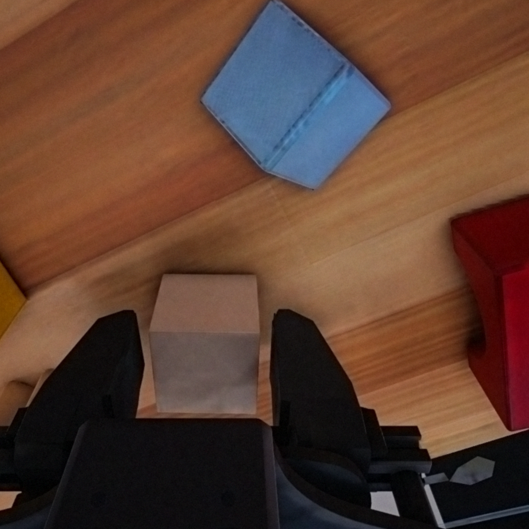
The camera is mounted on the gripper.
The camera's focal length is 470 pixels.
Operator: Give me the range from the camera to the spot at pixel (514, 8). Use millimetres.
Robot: Approximately 111 mm
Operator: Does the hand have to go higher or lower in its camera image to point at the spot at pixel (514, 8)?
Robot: Up
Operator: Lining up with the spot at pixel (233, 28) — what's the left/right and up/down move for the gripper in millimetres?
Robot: 8 mm right, 82 mm up
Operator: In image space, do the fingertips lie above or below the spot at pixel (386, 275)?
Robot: Below
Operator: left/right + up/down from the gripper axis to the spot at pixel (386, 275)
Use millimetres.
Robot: 56 mm right, 13 mm up
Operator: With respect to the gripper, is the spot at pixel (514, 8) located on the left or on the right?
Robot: Right
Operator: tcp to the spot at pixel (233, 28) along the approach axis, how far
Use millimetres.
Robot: Approximately 16 mm
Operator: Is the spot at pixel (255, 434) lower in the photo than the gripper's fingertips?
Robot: Yes
